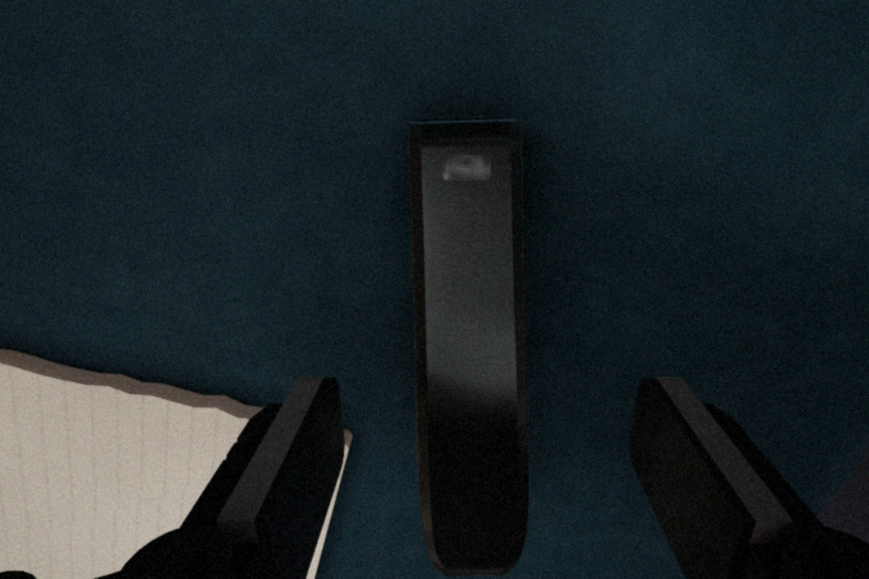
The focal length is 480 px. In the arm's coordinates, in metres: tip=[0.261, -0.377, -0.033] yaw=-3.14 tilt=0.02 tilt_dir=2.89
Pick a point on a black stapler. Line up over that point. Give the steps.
Black stapler: pixel (464, 386)
Where the gripper would land: (483, 374)
Gap right in the image ≈ -0.004 m
Gap up in the image ≈ -0.002 m
Image right, in the arm's axes = (cos(yaw), sin(yaw)) = (cos(-3.14), sin(-3.14)) = (-1.000, -0.002)
Image up, in the arm's axes = (-sin(yaw), cos(yaw)) = (0.002, -1.000)
Move = gap right × image right + gap up × image up = -0.004 × (-1.000, -0.002) + (-0.002) × (0.002, -1.000) = (0.004, 0.002) m
New position = tip + move = (0.261, -0.377) + (0.004, 0.002) = (0.265, -0.375) m
Length of the move = √(0.004² + 0.002²) = 0.004 m
Already lined up (within 0.02 m)? 0.004 < 0.02, so yes
